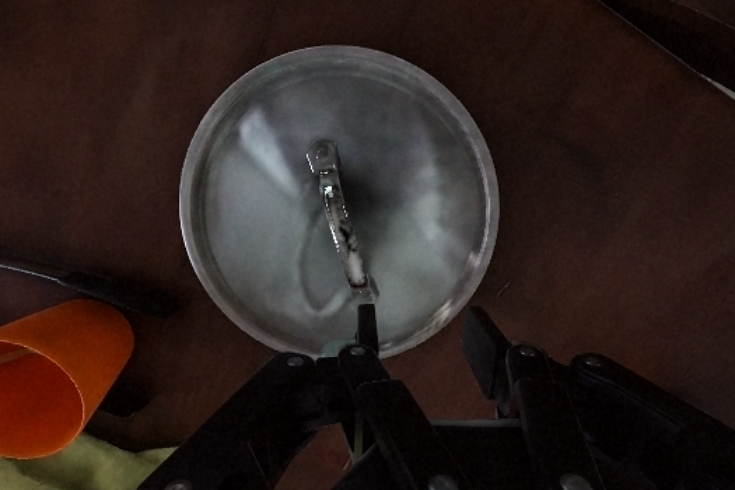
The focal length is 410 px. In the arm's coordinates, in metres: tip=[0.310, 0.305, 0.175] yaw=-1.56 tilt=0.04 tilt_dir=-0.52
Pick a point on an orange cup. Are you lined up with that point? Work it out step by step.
Orange cup: pixel (4, 403)
Going straight down, the gripper lands at: (392, 263)
Error right in the picture ≈ -0.237 m
Error up in the picture ≈ -0.088 m
Picture right, in the arm's axes = (cos(yaw), sin(yaw)) = (cos(-1.56), sin(-1.56)) = (0.011, -1.000)
Picture up, in the arm's axes = (-sin(yaw), cos(yaw)) = (1.000, 0.011)
Move = error right × picture right + error up × picture up = -0.237 × (0.011, -1.000) + (-0.088) × (1.000, 0.011) = (-0.091, 0.236) m
Target = tip + move = (0.310, 0.305) + (-0.091, 0.236) = (0.219, 0.541) m
Distance to move = √((-0.091)² + 0.236²) = 0.253 m
Lined up (within 0.02 m)? 0.253 ≥ 0.02, so no
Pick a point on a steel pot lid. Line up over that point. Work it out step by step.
Steel pot lid: pixel (280, 214)
Going straight down, the gripper lands at: (392, 263)
Error right in the picture ≈ -0.068 m
Error up in the picture ≈ 0.029 m
Picture right, in the arm's axes = (cos(yaw), sin(yaw)) = (cos(-1.56), sin(-1.56)) = (0.011, -1.000)
Picture up, in the arm's axes = (-sin(yaw), cos(yaw)) = (1.000, 0.011)
Move = error right × picture right + error up × picture up = -0.068 × (0.011, -1.000) + 0.029 × (1.000, 0.011) = (0.028, 0.068) m
Target = tip + move = (0.310, 0.305) + (0.028, 0.068) = (0.338, 0.373) m
Distance to move = √(0.028² + 0.068²) = 0.074 m
Lined up already (within 0.02 m)? 0.074 ≥ 0.02, so no
